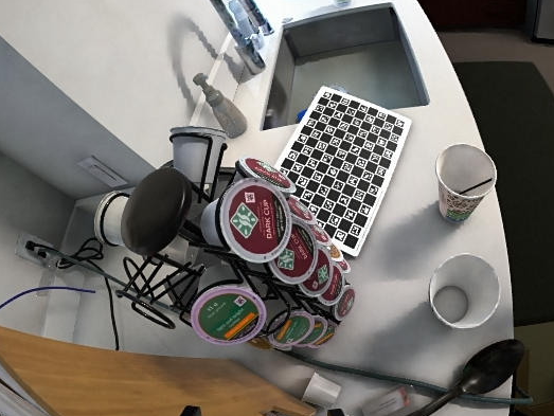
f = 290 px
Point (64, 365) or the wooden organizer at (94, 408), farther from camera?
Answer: Point (64, 365).
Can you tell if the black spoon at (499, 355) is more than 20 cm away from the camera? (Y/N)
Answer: Y.
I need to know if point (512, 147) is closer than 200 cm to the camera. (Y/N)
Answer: Y.
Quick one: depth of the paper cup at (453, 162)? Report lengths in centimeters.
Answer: 37.5 cm.
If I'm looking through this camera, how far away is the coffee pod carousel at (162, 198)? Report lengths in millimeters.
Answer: 181 mm.
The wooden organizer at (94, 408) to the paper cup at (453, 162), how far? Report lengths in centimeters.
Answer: 50.5 cm.
